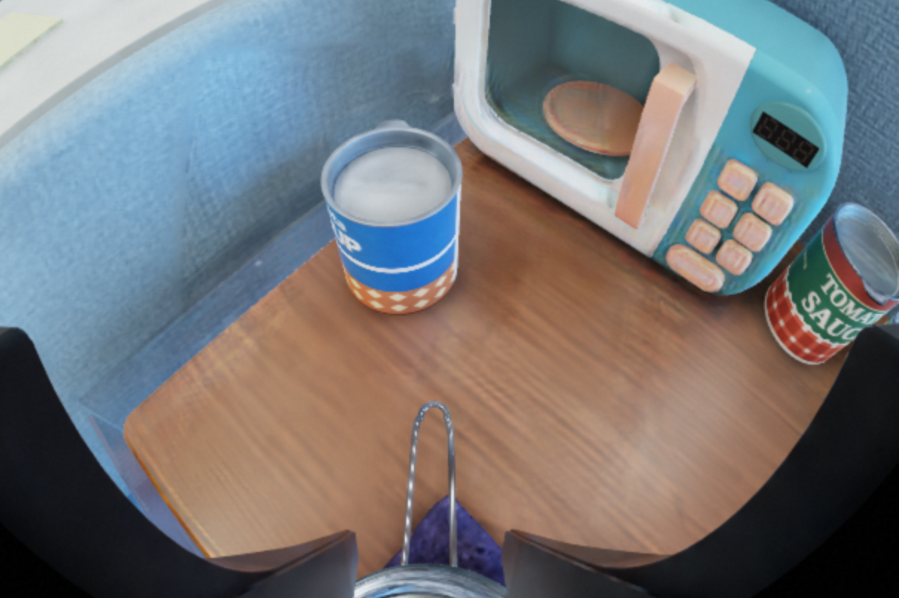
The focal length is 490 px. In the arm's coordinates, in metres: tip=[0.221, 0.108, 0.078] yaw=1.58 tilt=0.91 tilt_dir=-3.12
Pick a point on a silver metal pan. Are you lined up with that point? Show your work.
Silver metal pan: pixel (404, 566)
Where the gripper would land if lowered straight down: (432, 553)
Error right in the image ≈ -0.011 m
Error up in the image ≈ -0.006 m
Image right, in the arm's axes = (cos(yaw), sin(yaw)) = (cos(1.58), sin(1.58)) = (-0.009, 1.000)
Image up, in the arm's axes = (-sin(yaw), cos(yaw)) = (-1.000, -0.009)
Move = error right · image right + error up · image up = -0.011 · (-0.009, 1.000) + (-0.006) · (-1.000, -0.009) = (0.006, -0.011) m
New position = tip + move = (0.221, 0.108) + (0.006, -0.011) = (0.227, 0.097) m
Length of the move = √(0.006² + (-0.011)²) = 0.013 m
Lined up (within 0.02 m)? 0.013 < 0.02, so yes
